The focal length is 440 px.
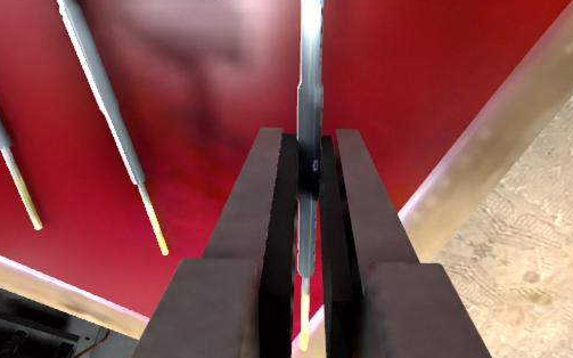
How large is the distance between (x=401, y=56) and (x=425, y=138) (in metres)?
0.022

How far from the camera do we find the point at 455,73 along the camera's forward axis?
0.104 metres

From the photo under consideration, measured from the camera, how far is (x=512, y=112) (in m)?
0.107

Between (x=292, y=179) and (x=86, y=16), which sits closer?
(x=292, y=179)

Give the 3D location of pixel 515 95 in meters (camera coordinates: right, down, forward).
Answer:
(0.055, -0.020, 0.105)

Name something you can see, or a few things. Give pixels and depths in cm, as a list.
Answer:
- precision screwdriver (310,41): 6.9 cm

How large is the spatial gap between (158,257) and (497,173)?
0.317ft

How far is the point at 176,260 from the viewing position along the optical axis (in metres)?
0.130

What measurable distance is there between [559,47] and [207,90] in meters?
0.083

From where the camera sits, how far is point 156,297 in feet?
0.448

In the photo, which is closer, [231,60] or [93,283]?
[231,60]

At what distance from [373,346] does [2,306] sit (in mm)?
742

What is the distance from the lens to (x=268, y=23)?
0.101 meters

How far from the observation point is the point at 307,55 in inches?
2.76

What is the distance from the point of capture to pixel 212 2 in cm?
9.9

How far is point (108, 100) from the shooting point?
10.5 centimetres

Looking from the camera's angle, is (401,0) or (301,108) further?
(401,0)

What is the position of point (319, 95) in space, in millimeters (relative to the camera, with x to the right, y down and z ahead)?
(5, -14, 73)
